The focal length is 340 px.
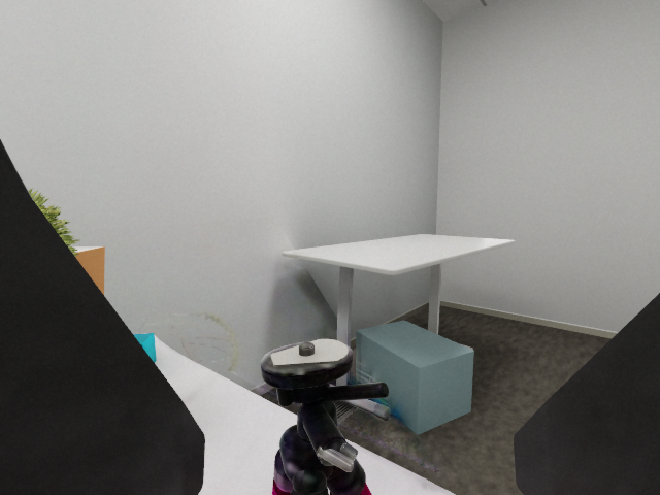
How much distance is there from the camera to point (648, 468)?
1.89 inches

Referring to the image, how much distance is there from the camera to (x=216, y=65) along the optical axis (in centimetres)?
136.6

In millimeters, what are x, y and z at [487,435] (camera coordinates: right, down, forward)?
(644, 770, 1372)

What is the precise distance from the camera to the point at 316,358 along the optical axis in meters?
0.12

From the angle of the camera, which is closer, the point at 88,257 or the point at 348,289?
the point at 88,257

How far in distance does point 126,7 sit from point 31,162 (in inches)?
23.60

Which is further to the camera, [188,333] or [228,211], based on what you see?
[228,211]

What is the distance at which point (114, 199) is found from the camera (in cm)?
113.0

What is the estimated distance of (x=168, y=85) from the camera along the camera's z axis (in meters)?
1.23

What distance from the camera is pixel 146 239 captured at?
1.22m

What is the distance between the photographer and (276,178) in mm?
1649

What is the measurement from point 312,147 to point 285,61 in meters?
0.43

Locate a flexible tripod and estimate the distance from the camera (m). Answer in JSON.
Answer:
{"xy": [308, 366], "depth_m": 0.116}

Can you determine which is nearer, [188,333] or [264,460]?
[264,460]

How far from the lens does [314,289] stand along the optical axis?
1.91 meters

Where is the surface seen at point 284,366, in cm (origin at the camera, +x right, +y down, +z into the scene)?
(-1.6, 4.2, 11.7)

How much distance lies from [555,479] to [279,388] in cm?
7.7

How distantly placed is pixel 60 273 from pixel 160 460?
0.04m
